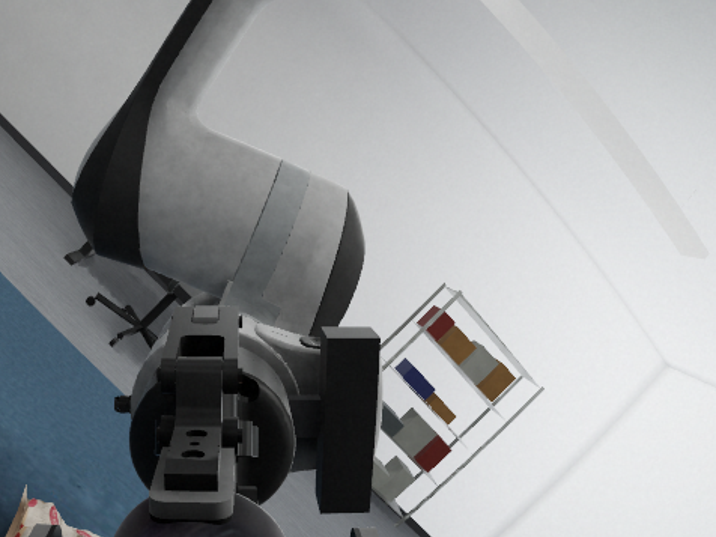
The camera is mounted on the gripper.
[request] Camera-to-spot at <211, 531> range in mm? Just the number.
[reply] 156
[request] In this image, which is closer: the spot at <11, 467> or the spot at <238, 263>?
[reply] spot at <238, 263>
[request] Hey, which is nearer the camera, the spot at <334, 196> or the spot at <288, 363>?
[reply] spot at <288, 363>
[request] Estimate the distance from the camera to the spot at <179, 181>. Use mm. Just the number.
[reply] 362
[request] Tell me the distance from the viewpoint to the spot at <300, 176>. Use mm. Just the number.
[reply] 395
